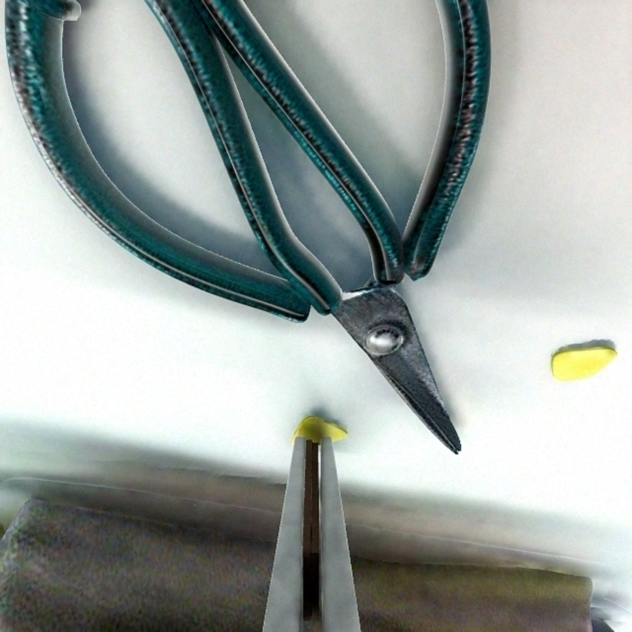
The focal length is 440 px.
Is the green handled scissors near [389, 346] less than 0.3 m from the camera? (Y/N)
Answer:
Y
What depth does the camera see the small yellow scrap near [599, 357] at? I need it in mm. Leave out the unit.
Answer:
144
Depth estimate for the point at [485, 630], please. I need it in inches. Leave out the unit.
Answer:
8.0
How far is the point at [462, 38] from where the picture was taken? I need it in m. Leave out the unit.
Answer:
0.086
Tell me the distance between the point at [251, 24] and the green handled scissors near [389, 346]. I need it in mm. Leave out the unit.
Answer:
86
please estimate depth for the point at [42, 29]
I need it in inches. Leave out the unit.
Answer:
3.4
